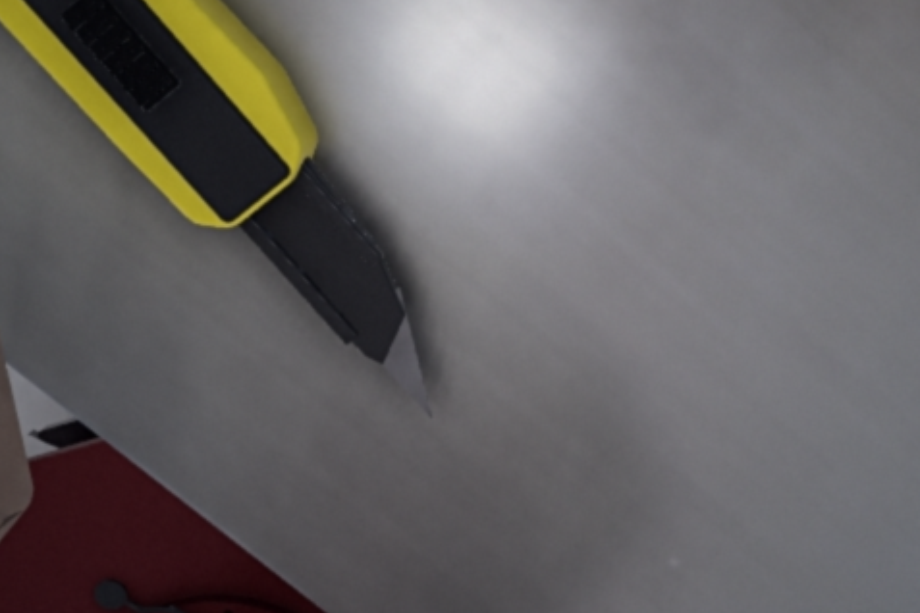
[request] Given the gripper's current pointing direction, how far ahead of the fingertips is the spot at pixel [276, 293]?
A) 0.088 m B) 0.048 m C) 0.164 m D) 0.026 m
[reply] C)
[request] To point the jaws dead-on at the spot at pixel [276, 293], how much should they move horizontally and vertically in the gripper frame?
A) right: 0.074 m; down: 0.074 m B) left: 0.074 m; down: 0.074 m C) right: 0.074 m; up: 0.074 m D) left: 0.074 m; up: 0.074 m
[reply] B)
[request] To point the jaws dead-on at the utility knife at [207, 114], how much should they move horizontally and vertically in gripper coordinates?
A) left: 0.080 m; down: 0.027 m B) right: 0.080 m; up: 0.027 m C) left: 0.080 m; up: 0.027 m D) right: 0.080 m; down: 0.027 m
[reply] A)
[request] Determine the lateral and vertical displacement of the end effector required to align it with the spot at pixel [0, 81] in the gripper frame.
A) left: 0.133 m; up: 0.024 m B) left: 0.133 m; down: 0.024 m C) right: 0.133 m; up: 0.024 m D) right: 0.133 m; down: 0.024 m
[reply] B)
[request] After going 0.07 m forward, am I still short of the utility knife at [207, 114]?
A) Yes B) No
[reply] A)
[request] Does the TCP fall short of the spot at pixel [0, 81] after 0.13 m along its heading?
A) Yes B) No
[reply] A)
